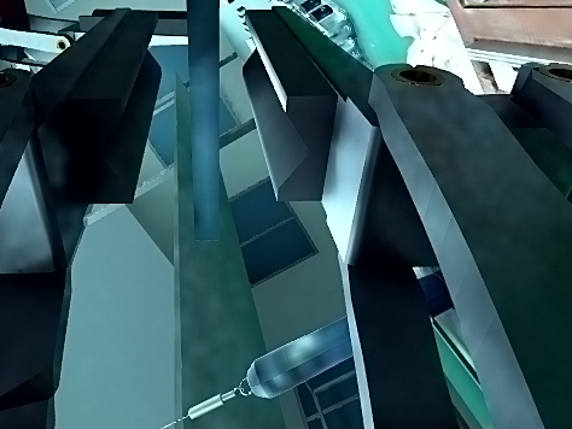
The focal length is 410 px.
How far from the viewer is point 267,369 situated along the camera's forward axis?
0.46m

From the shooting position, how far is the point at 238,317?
1.35 metres

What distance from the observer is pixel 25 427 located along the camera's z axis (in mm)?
41

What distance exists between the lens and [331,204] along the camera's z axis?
0.07 metres

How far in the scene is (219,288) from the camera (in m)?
1.30

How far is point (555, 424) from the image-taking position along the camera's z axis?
20 mm

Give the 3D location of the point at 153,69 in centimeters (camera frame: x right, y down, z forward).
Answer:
(-3.8, -4.1, 10.1)

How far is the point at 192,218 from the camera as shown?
138.7 centimetres

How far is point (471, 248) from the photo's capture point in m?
0.03

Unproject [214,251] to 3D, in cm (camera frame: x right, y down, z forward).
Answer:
(-28.2, 10.4, 145.7)

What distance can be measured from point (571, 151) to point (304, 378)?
437 mm
